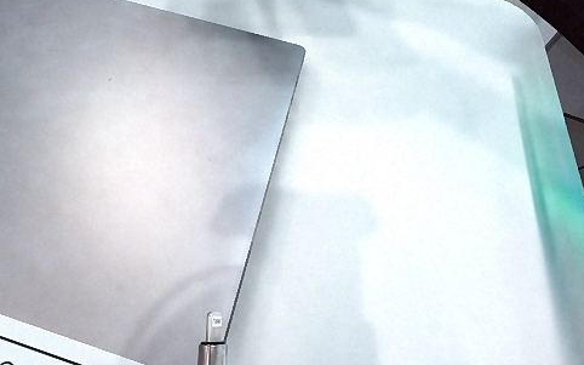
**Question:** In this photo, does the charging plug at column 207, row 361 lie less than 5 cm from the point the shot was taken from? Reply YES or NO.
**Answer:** NO

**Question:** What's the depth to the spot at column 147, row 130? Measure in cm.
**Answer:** It's roughly 20.8 cm from the lens.

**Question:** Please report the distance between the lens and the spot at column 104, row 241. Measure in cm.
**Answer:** The spot at column 104, row 241 sits about 16.7 cm away.

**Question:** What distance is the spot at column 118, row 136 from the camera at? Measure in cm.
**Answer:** Around 20.2 cm.

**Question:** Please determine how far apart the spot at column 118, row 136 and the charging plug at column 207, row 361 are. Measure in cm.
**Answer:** It comes to 15.0 cm.

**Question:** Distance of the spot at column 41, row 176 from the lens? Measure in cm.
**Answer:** Somewhere near 17.7 cm.

